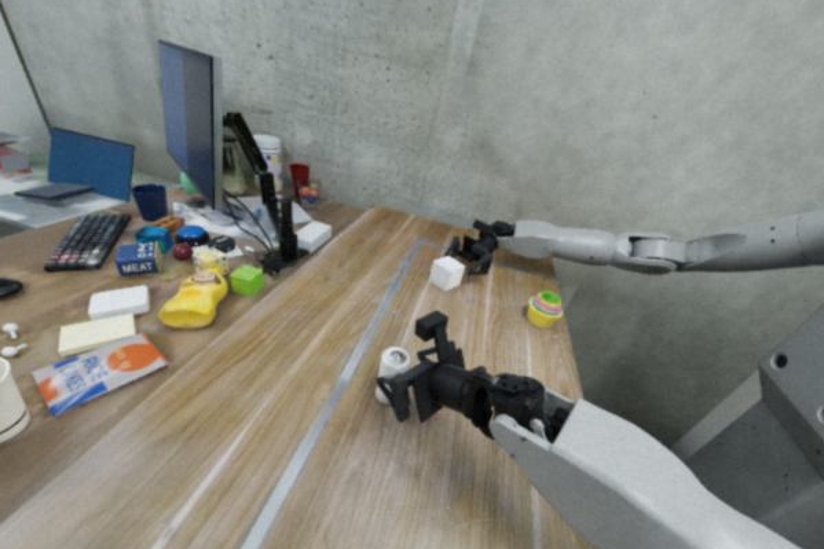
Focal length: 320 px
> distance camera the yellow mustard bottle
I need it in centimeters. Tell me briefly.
Close to 71.2cm.
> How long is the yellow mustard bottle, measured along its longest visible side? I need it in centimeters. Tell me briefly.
It's about 17.1cm long.
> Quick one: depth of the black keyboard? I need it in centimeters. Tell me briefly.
79.2cm from the camera.
